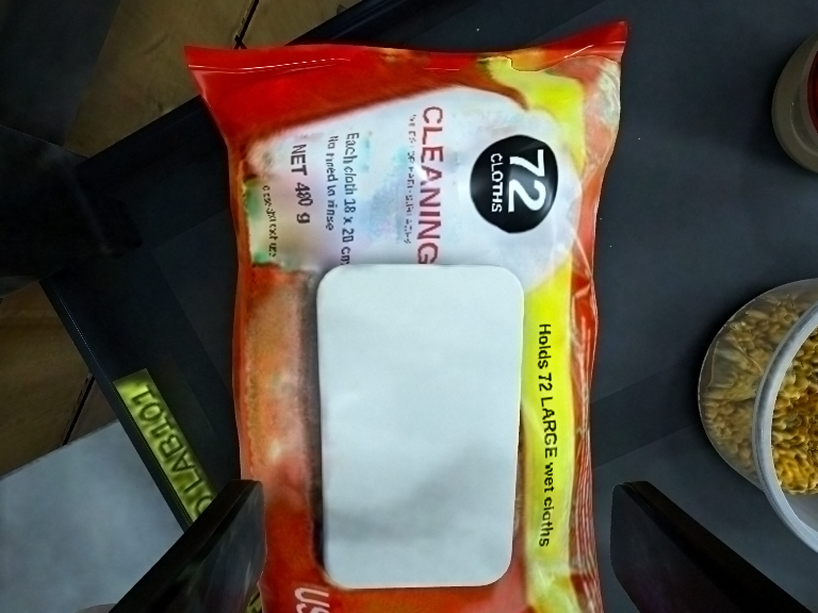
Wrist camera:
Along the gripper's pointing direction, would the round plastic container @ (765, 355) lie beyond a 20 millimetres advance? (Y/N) Y.
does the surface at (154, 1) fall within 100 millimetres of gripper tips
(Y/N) N.
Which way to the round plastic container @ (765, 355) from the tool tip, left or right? right
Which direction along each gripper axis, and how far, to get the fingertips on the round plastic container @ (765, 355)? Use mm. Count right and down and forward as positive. 126, -27, 39
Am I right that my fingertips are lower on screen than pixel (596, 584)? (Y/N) N.
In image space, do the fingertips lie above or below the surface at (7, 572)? Above.
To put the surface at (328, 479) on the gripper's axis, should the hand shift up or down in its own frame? down
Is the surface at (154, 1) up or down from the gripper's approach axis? up
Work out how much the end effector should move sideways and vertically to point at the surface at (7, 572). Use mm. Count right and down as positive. -201, 86
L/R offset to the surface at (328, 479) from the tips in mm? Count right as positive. -33
